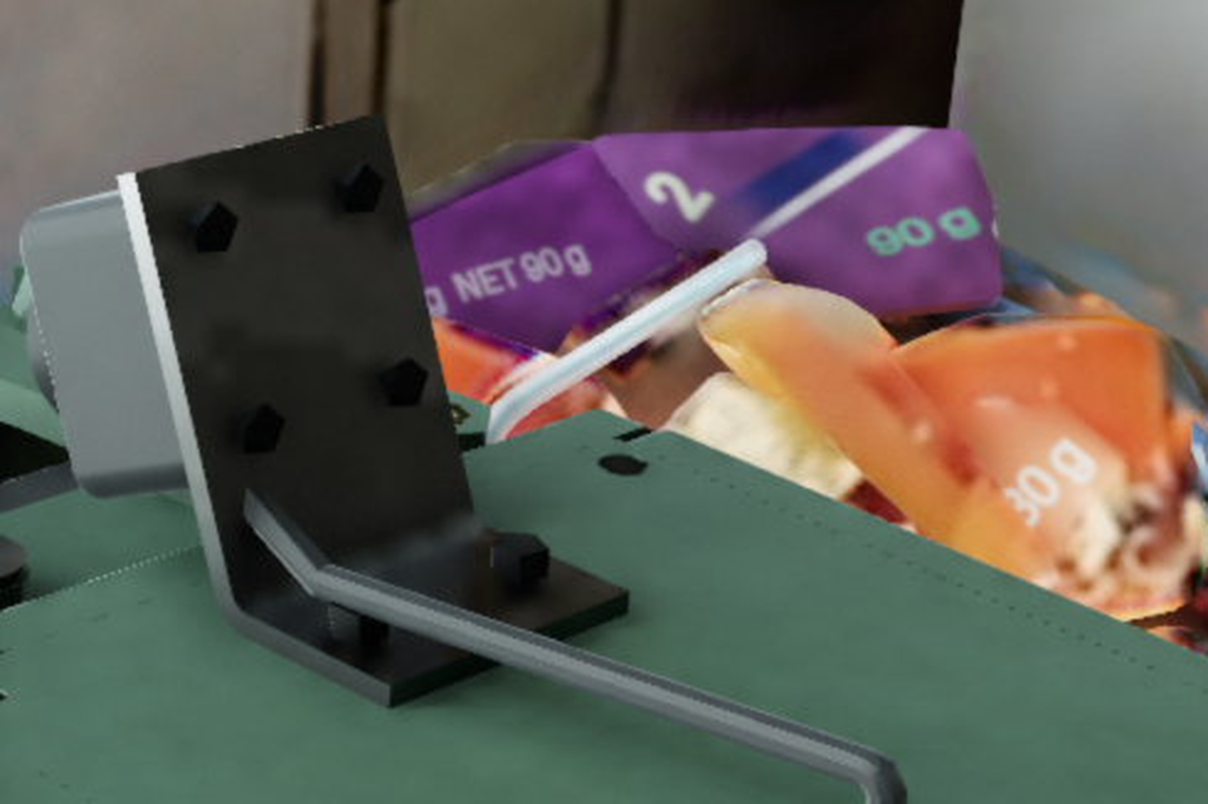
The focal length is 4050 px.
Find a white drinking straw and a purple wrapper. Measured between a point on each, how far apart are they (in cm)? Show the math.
White drinking straw: pixel (528, 390), depth ~ 59.6 cm
Purple wrapper: pixel (819, 230), depth ~ 65.4 cm
Gap in the image plane ~ 4.9 cm
Depth gap = 65.4 - 59.6 = 5.8 cm
Total distance = sqrt(gap in the image plane**2 + depth gap**2) = sqrt(4.9**2 + 5.8**2) = 7.6 cm
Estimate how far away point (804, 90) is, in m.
0.925
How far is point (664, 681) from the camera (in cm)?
29.0
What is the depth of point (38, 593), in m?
0.334
